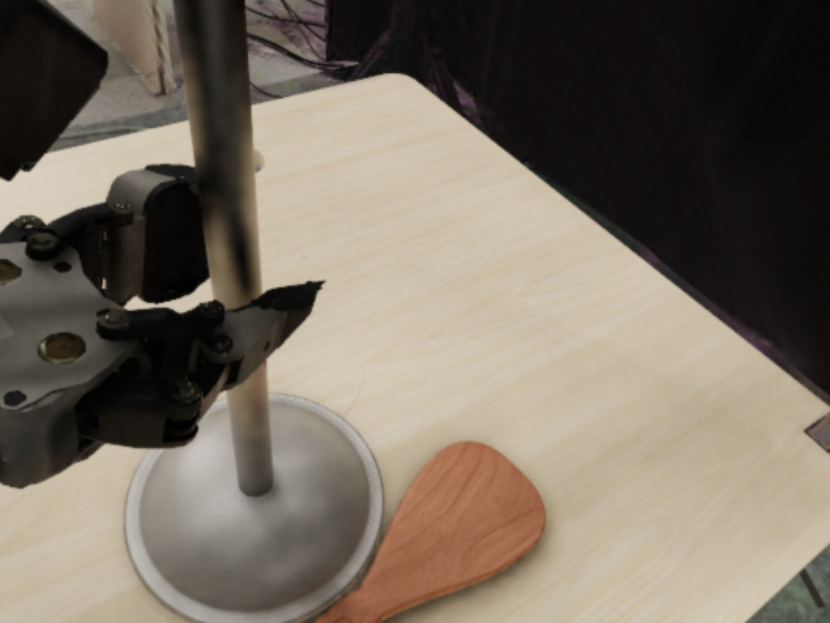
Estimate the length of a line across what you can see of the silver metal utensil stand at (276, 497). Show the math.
Actual size ~ 14.8 cm
Edge pixels: (151, 595), (360, 434)
Size in pixels = sqrt((360 - 151)**2 + (595 - 434)**2) = 264 px
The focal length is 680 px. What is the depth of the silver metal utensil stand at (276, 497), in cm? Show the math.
Distance from the camera = focal length * actual size / size in pixels = 680 * 14.8 / 264 = 38.1 cm
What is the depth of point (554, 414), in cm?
46.3
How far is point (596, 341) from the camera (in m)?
0.515
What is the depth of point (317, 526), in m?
0.375
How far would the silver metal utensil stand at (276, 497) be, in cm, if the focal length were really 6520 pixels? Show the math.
Distance from the camera = focal length * actual size / size in pixels = 6520 * 14.8 / 264 = 365.5 cm
